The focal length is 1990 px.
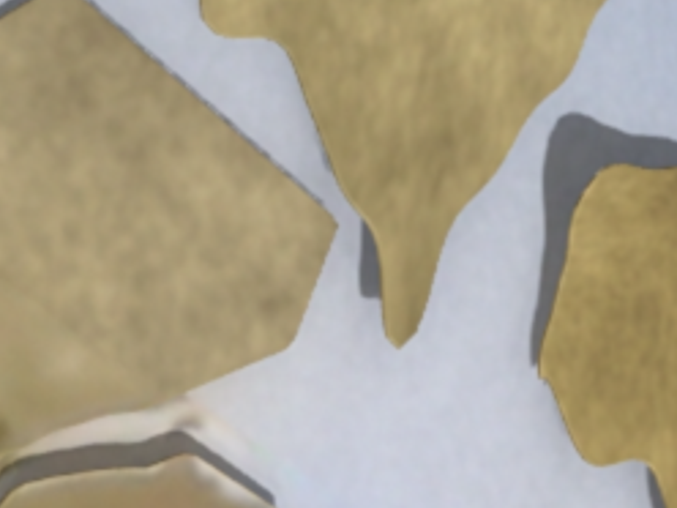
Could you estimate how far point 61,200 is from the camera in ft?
1.043

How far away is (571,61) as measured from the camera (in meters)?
0.394

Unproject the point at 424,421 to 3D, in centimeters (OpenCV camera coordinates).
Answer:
(1.6, 3.1, 37.1)

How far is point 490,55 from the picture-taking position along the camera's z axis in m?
0.380

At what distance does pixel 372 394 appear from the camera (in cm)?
36.3

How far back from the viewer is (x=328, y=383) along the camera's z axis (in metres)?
0.357

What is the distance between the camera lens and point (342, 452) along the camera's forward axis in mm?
359

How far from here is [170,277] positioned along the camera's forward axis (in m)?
0.331

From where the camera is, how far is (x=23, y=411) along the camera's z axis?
314 mm

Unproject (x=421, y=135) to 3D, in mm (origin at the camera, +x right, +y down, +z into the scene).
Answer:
(15, -22, 365)

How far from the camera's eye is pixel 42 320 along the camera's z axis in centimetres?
31.5
